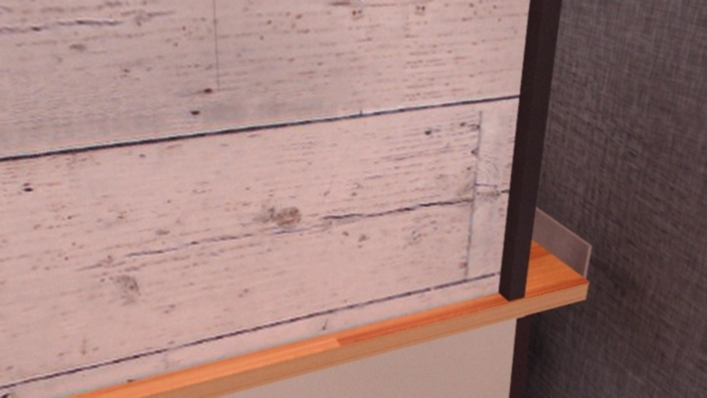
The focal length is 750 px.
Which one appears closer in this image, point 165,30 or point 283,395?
point 165,30

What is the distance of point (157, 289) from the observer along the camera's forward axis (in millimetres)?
347

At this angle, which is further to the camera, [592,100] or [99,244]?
[592,100]

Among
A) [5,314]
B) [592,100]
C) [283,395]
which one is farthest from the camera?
[592,100]

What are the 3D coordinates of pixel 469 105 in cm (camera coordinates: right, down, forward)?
(5.9, -4.7, 37.9)

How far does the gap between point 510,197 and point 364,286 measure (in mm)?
95

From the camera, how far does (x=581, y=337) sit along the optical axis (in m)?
0.518

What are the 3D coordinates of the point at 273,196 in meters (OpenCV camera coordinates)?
(-0.037, -0.001, 0.353)

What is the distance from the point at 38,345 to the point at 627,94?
0.345m

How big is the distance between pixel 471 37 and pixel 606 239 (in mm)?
188

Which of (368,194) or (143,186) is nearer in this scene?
(143,186)

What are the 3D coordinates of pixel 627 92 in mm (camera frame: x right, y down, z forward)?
(162, -63, 443)

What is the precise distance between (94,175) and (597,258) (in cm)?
32.4

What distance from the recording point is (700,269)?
0.415 m

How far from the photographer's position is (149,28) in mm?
298

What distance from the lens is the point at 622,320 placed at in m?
0.477

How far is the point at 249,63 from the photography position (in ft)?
1.055

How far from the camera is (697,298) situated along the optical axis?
420mm

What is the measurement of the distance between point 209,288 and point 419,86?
140 mm

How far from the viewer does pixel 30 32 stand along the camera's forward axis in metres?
0.281

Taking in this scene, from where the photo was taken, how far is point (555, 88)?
1.645 feet

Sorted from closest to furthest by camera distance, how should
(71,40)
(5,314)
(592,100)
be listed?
(71,40), (5,314), (592,100)

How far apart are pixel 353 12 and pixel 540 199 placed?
0.257 m
